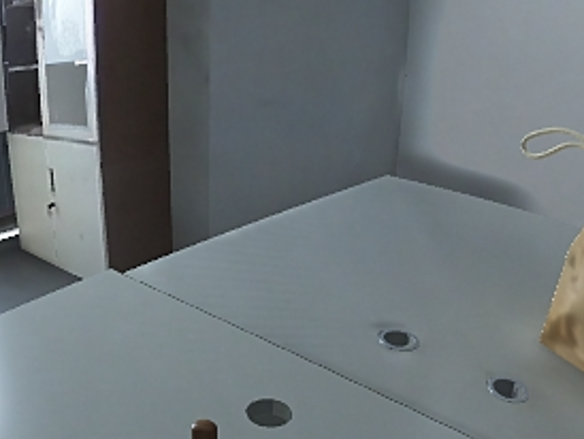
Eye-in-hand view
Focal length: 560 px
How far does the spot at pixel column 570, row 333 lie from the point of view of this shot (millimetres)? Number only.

836

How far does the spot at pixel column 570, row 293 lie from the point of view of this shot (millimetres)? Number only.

833

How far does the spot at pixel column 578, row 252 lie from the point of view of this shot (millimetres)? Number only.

814

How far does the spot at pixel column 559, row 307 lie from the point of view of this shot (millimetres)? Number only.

854

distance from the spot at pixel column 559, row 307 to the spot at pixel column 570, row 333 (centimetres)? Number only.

4.6

